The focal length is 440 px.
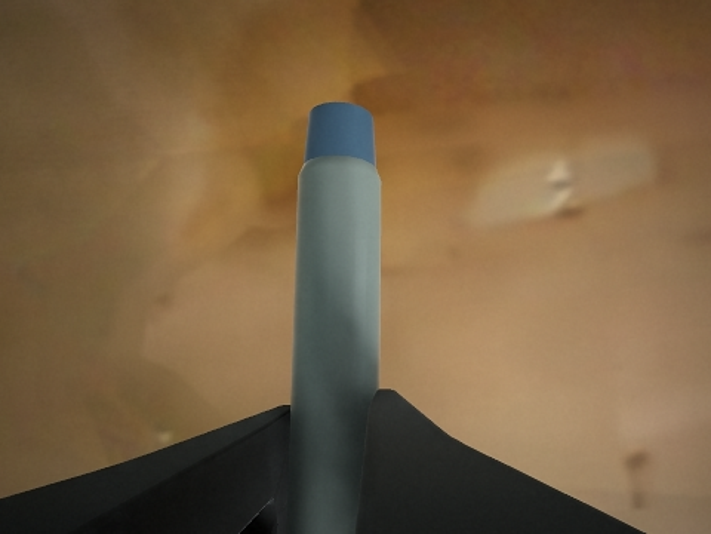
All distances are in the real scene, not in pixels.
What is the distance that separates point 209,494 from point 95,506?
1.2 centimetres

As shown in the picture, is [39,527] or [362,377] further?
[362,377]

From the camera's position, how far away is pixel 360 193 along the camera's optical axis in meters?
0.07

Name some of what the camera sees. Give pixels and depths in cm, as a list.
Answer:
- grey pen (339, 230): 6.4 cm

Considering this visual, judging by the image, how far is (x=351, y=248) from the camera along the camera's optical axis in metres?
0.06

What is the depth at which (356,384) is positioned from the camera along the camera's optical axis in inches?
2.44

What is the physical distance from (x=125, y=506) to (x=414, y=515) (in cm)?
2.0

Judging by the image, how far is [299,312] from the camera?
65 millimetres

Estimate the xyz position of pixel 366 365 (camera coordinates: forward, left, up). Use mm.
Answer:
(63, -2, -14)

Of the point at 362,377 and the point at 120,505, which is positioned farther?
the point at 362,377

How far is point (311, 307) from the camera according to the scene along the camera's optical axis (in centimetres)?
6.4

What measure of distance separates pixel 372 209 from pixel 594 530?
2.14 inches

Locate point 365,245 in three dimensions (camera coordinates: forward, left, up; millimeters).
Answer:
(65, -2, 3)

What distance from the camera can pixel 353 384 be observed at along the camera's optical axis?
0.06m

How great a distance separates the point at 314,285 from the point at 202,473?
0.099 feet

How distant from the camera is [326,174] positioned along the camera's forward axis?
6.6 cm

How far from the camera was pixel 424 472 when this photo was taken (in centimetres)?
2.6
